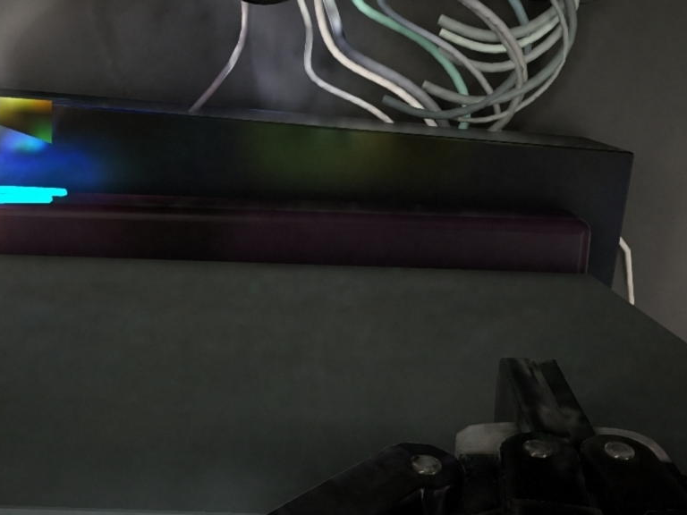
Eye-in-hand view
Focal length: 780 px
* **the point at <319, 232> observed depth (m):** 0.376
* **the point at <60, 95> range from camera (m):** 0.473
* **the point at <574, 122> depth (m):** 0.495
* **the point at <319, 232> → the point at <177, 47> length (m):** 0.187
* **camera range to the point at <603, 383> (m):** 0.224
* **the point at <443, 406>/the point at <177, 47> farther from lens:** point at <177, 47>
